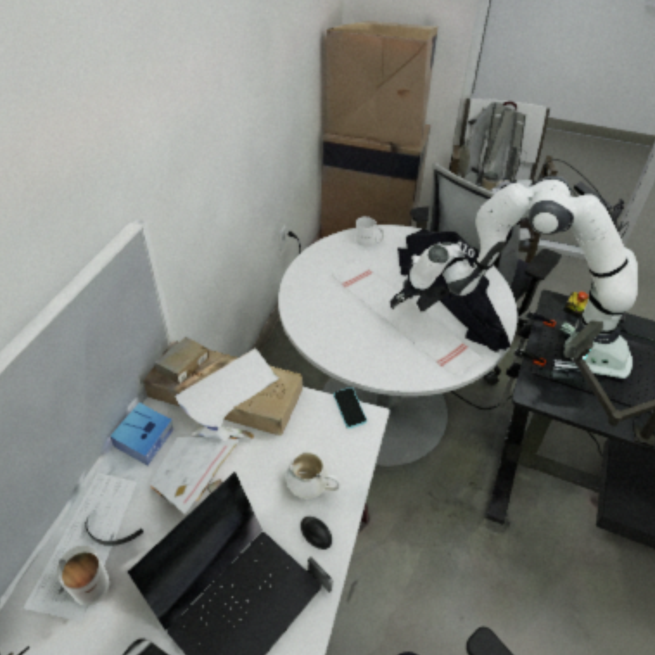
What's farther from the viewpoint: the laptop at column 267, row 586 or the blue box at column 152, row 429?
blue box
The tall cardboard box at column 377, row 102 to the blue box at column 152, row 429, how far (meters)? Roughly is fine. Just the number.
2.0
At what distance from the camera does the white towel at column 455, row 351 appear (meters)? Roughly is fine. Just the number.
2.0
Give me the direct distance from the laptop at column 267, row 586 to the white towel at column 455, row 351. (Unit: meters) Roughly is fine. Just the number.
1.0
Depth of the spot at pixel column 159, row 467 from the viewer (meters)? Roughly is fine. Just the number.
1.7
